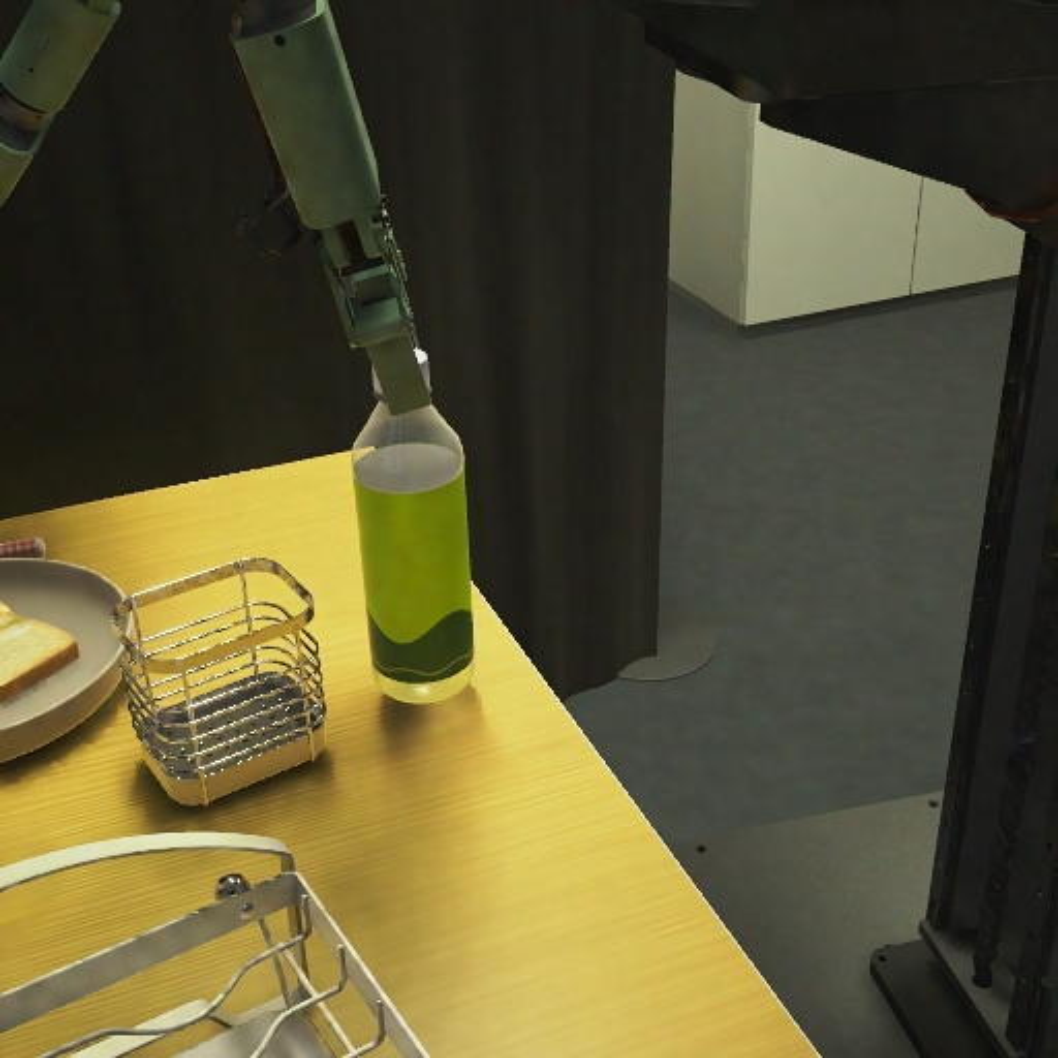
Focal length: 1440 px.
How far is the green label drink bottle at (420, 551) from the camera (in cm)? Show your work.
Actual size ≈ 6.2 cm
Opposite edges: (360, 555), (468, 548)
Size in the image = sqrt((468 - 360)^2 + (555 - 548)^2) = 108 px
Distance = focal length * actual size / size in the image = 1440 * 6.2 / 108 = 82.7 cm
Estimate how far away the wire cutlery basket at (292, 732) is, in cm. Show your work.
Actual size ≈ 12.3 cm
Opposite edges: (193, 574), (261, 778)
Size in the image = sqrt((261 - 193)^2 + (778 - 574)^2) = 215 px
Distance = focal length * actual size / size in the image = 1440 * 12.3 / 215 = 82.4 cm
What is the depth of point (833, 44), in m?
0.564
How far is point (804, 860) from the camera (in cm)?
127.5
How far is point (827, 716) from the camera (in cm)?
207.5
